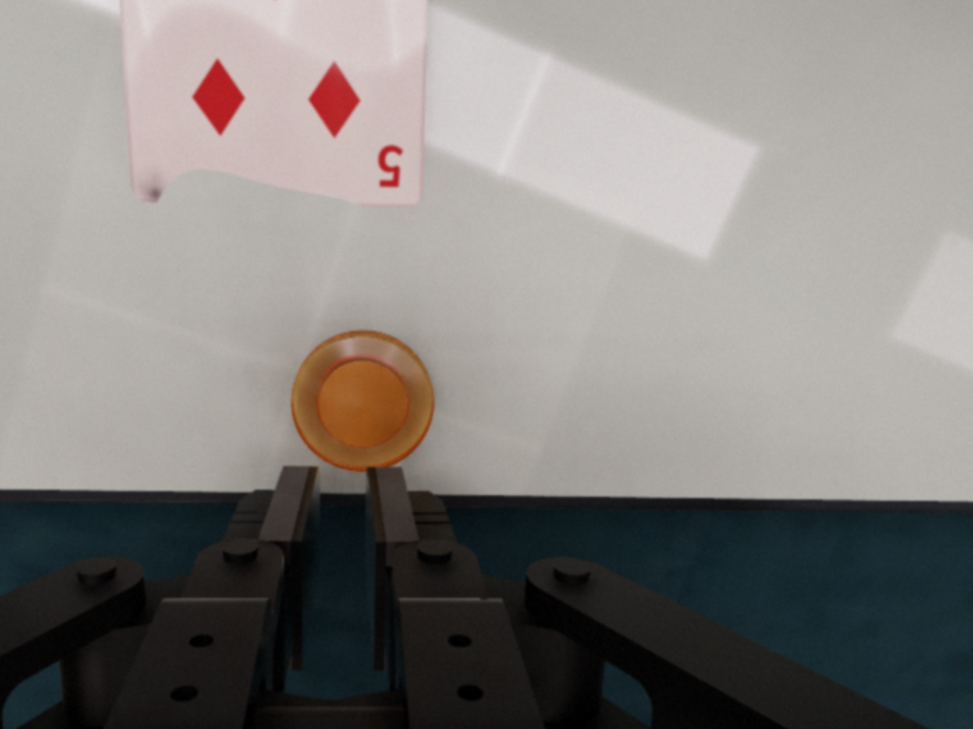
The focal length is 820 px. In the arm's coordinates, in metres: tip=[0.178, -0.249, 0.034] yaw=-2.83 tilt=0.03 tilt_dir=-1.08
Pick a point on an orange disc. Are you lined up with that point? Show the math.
Orange disc: pixel (384, 416)
Where the gripper would land: (344, 487)
Error right in the image ≈ 0.009 m
Error up in the image ≈ 0.018 m
Image right, in the arm's axes = (cos(yaw), sin(yaw)) = (cos(-2.83), sin(-2.83)) = (-0.952, -0.307)
Image up, in the arm's axes = (-sin(yaw), cos(yaw)) = (0.307, -0.952)
Move = error right * image right + error up * image up = 0.009 * (-0.952, -0.307) + 0.018 * (0.307, -0.952) = (-0.003, -0.020) m
Goal = tip + move = (0.178, -0.249) + (-0.003, -0.020) = (0.175, -0.269) m
Distance to move = sqrt((-0.003)^2 + (-0.020)^2) = 0.02022 m
Lined up (within 0.02 m)? 0.02022 >= 0.02, so no
